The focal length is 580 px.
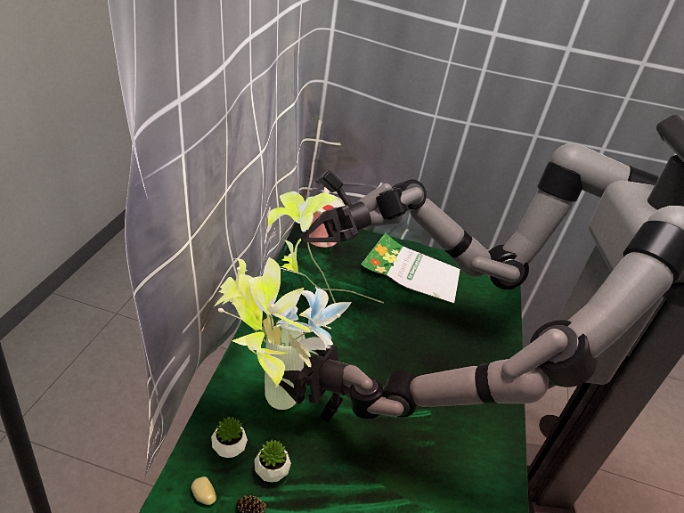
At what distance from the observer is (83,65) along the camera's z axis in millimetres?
2163

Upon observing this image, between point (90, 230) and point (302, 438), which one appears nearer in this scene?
point (302, 438)

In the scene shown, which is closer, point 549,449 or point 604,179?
point 604,179

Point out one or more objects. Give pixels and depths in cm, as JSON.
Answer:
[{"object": "potted succulent", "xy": [272, 468], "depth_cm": 102.0}, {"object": "yellow lily", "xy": [290, 201], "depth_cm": 116.5}, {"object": "plant food packet", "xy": [422, 273], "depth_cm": 156.4}]

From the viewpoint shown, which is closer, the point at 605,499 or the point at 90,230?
the point at 605,499

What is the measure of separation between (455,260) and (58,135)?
1.61 metres

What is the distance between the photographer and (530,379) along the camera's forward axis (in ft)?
2.90

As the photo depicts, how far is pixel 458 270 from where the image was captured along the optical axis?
1624 mm

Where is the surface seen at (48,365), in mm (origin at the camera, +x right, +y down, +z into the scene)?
(-1044, 388, 2076)

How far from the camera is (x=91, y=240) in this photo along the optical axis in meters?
2.53

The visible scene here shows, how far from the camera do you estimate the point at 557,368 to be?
869 millimetres

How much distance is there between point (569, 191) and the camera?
1.22 metres

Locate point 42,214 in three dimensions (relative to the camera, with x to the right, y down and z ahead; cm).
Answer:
(-111.8, -15.8, 217.5)

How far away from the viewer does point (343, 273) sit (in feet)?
5.07

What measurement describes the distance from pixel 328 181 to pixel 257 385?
44.6 cm

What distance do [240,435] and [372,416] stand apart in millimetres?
244

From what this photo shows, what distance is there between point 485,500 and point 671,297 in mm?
488

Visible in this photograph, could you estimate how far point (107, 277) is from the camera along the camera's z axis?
247.7 cm
